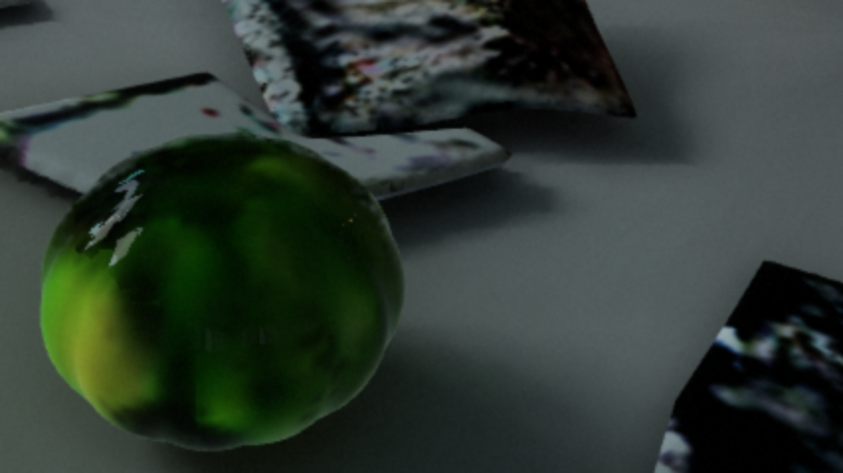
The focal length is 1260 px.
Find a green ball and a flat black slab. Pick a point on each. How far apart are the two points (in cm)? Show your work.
Green ball: pixel (226, 252), depth: about 21.2 cm
Flat black slab: pixel (780, 373), depth: about 26.6 cm
Offset in the image plane: about 10.8 cm
Depth offset = 26.6 - 21.2 = 5.4 cm
Total distance = sqrt(offset in the image plane^2 + depth offset^2) = sqrt(10.8^2 + 5.4^2) = 12.1 cm
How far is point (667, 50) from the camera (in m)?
0.410
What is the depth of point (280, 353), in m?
0.211
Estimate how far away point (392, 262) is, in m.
0.235
